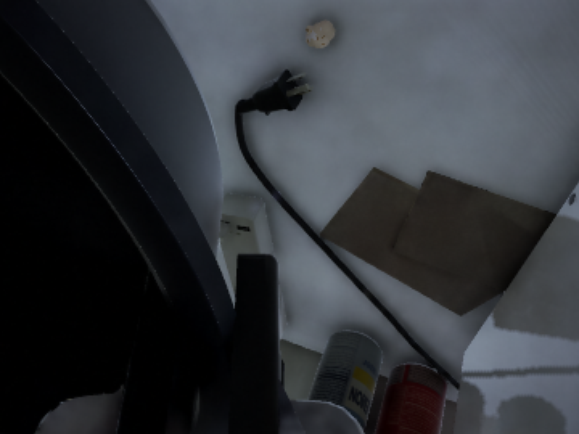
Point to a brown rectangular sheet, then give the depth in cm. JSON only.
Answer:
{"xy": [362, 232], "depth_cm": 54.2}

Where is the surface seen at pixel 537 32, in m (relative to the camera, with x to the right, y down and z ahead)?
(0.157, -0.116, 0.372)

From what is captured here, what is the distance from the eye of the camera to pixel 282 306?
65.8cm

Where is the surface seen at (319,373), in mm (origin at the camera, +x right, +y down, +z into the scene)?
(31, 169, 624)

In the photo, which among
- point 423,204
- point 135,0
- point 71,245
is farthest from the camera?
point 423,204

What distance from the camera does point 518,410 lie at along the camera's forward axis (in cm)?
38.0

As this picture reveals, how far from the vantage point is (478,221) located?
1.595 ft

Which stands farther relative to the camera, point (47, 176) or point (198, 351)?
point (47, 176)

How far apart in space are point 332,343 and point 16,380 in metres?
0.494

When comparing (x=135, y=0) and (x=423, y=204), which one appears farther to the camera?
(x=423, y=204)

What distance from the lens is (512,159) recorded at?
441 millimetres

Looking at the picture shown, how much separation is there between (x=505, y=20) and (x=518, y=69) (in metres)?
0.037

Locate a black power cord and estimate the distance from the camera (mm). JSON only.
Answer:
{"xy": [275, 95], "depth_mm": 443}

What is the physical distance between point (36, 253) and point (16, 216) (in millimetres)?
17

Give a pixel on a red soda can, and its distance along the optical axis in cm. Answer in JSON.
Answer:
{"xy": [402, 423], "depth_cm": 60.0}

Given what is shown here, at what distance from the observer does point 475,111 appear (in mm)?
423

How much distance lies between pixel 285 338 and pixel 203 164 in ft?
2.048

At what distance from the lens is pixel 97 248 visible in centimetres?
17.5

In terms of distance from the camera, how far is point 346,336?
0.642m

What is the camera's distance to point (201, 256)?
79mm
